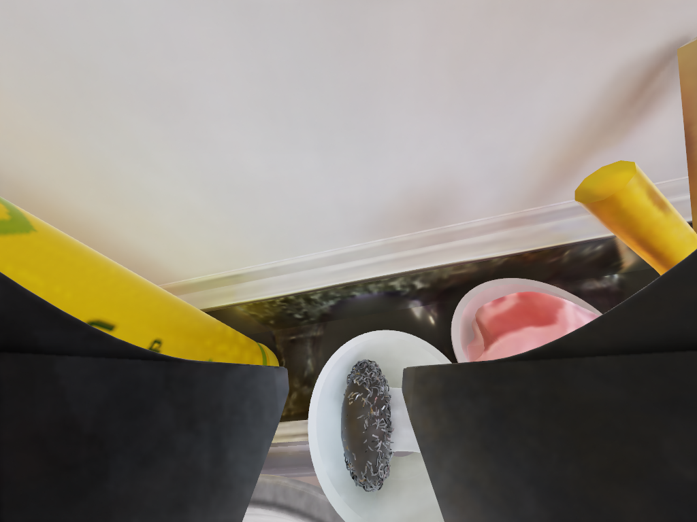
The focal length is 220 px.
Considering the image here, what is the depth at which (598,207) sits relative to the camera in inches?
3.42

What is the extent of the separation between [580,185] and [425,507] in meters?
0.17

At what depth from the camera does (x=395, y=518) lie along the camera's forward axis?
0.11 meters

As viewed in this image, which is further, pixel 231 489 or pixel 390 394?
pixel 390 394

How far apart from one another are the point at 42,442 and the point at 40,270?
85 millimetres

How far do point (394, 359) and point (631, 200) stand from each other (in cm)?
14.6

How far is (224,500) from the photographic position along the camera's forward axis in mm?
49

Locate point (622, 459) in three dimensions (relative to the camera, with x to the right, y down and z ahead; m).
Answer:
(0.026, 0.019, 0.021)

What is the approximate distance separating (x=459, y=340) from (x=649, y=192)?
104 millimetres

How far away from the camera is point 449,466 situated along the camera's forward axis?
54 millimetres

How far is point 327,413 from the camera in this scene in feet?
0.47

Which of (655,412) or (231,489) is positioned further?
(231,489)

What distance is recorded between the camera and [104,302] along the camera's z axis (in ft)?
0.28

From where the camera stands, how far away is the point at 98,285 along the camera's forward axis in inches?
3.30

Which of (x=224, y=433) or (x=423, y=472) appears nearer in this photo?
(x=224, y=433)

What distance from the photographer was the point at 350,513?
0.352 ft

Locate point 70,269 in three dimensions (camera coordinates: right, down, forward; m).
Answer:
(-0.096, 0.003, 0.077)
